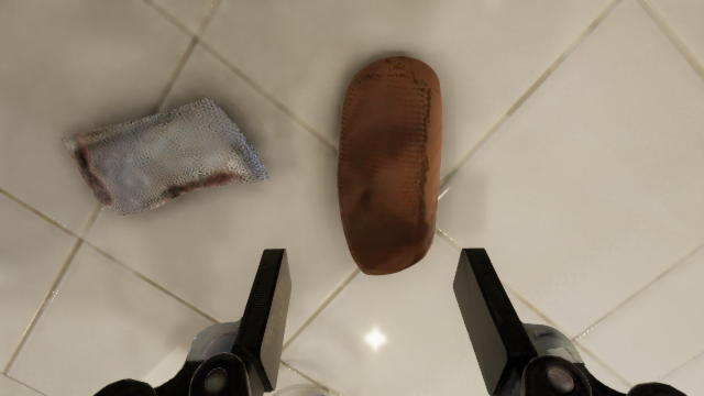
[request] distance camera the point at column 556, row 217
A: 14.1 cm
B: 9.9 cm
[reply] A
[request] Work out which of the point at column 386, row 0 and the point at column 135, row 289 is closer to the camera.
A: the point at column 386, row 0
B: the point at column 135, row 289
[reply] A
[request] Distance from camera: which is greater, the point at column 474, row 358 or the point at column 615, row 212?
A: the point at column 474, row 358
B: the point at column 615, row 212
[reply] A
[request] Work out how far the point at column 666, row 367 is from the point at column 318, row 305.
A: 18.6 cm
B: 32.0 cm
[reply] A
